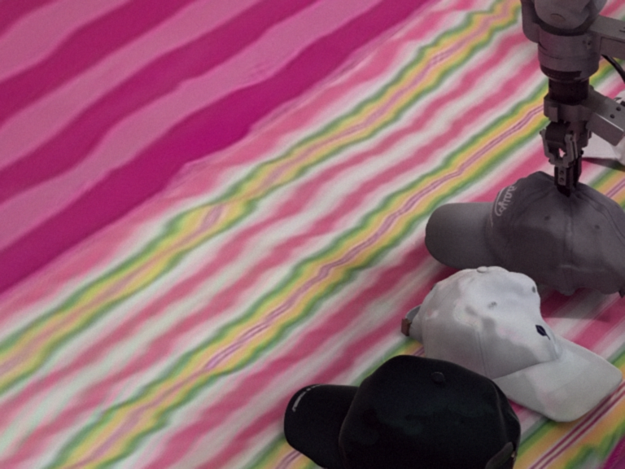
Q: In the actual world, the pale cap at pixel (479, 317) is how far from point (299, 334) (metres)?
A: About 0.26 m.
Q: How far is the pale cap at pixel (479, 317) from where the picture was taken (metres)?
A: About 2.20 m.
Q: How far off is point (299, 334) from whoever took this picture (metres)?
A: About 2.34 m.
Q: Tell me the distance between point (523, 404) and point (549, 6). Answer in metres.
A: About 0.46 m.
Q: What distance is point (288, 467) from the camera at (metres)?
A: About 2.10 m.
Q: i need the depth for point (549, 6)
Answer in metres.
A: About 2.14 m.
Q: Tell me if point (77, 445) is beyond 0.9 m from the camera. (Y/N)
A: Y.
